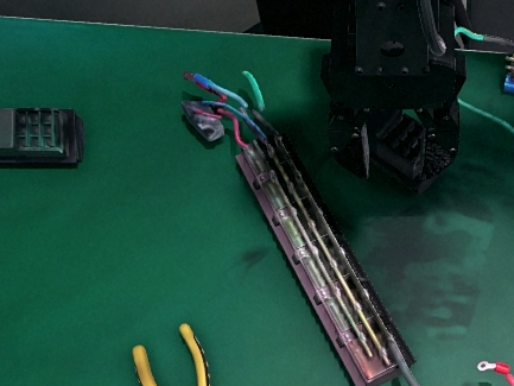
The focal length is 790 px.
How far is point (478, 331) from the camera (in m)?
0.65
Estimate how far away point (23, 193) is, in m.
0.74
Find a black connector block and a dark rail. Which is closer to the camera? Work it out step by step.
Black connector block: pixel (4, 128), depth: about 71.2 cm
Dark rail: pixel (382, 348), depth: about 60.8 cm
Compare the depths: 60.8 < 71.2
Closer: dark rail
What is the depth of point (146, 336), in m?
0.66
